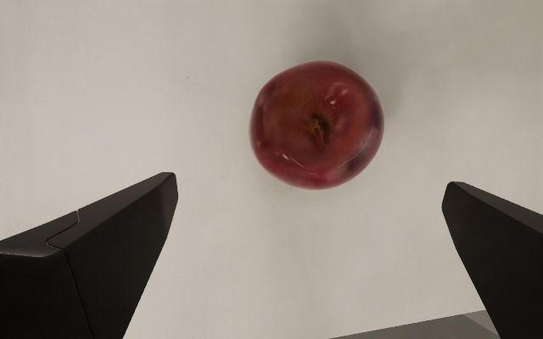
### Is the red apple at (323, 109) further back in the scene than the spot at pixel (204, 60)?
No

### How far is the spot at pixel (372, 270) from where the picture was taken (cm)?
About 24.7cm

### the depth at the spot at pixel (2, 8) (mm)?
About 277mm

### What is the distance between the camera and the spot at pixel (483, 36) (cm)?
About 26.2cm

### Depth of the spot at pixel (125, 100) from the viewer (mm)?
About 266mm

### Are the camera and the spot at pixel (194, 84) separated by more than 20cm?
Yes

